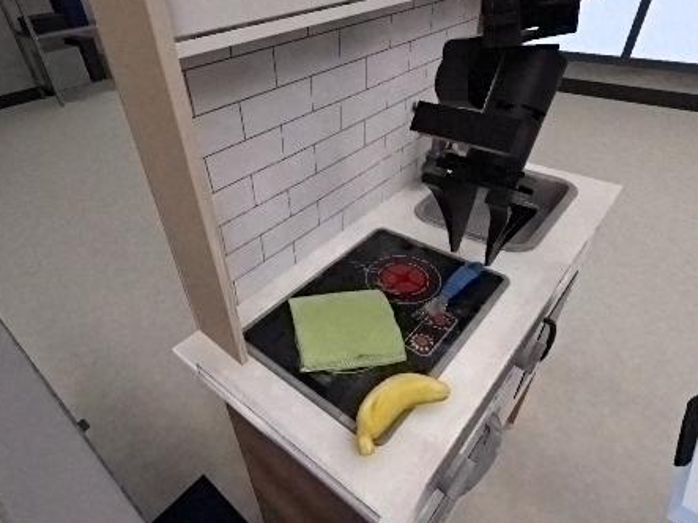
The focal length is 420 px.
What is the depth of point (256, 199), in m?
0.454
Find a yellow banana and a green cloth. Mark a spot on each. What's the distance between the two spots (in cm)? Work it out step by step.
Yellow banana: at (388, 393), depth ≈ 35.4 cm
Green cloth: at (339, 333), depth ≈ 44.1 cm
Difference in the image plane ≈ 5.2 cm
Depth difference = 44.1 - 35.4 = 8.7 cm
Distance = √(difference in the image plane² + depth difference²) = √(5.2² + 8.7²) = 10.1 cm
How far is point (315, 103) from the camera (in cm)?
46.6
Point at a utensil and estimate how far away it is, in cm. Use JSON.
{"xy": [462, 279], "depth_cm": 48.0}
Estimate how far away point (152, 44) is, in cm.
24.5
